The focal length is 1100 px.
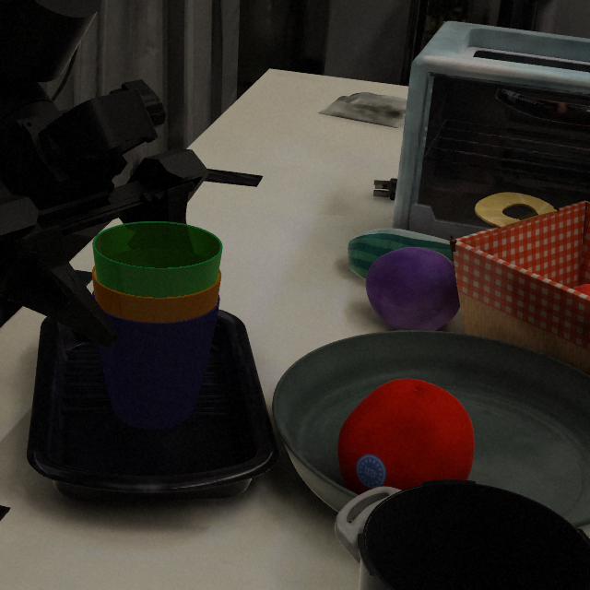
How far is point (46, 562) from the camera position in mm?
621

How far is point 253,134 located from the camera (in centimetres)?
141.0

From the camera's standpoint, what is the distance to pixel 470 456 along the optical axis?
0.663 meters

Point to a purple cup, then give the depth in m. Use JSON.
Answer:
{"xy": [158, 356], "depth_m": 0.654}

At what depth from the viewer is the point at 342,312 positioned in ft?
3.118

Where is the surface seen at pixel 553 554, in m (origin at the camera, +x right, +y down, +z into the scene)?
(0.133, 0.134, 0.569)

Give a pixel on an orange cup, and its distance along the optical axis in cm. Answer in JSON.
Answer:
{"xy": [120, 302], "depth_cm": 64.1}

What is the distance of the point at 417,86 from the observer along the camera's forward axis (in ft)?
3.174

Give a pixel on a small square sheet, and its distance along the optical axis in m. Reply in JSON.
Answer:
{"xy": [375, 107], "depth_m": 1.524}

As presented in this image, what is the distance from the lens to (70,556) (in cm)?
62.8

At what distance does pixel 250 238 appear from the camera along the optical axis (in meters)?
1.087

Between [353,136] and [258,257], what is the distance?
43.9 centimetres

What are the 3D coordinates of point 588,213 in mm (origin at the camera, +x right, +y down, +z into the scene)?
(255, -71, 957)

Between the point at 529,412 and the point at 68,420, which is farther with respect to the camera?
the point at 529,412

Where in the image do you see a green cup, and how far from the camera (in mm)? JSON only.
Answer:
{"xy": [163, 253], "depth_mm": 703}

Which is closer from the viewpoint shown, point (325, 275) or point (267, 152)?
point (325, 275)

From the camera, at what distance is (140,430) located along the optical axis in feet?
2.461

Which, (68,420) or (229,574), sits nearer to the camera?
(229,574)

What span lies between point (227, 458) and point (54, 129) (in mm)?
239

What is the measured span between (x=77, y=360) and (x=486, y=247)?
1.083 ft

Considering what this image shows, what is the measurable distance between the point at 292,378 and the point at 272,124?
0.741m
